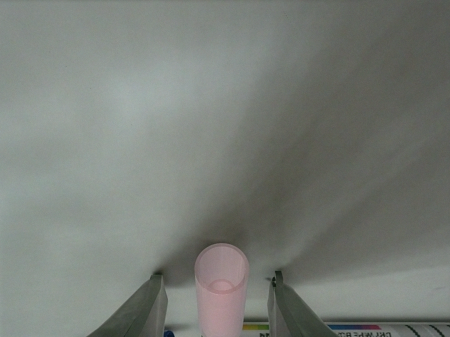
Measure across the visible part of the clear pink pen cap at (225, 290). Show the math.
Real size ≈ 1.2 cm
Edges: (195, 290), (246, 290)
Apparent size = 246 - 195 = 51 px
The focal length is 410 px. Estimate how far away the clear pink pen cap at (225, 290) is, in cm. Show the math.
Distance from the camera = focal length × real size / apparent size = 410 × 1.2 / 51 = 9.6 cm
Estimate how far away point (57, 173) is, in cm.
7.6
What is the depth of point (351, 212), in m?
0.087
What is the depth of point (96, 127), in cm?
6.6
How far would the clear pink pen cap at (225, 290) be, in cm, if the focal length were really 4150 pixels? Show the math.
Distance from the camera = focal length × real size / apparent size = 4150 × 1.2 / 51 = 97.6 cm
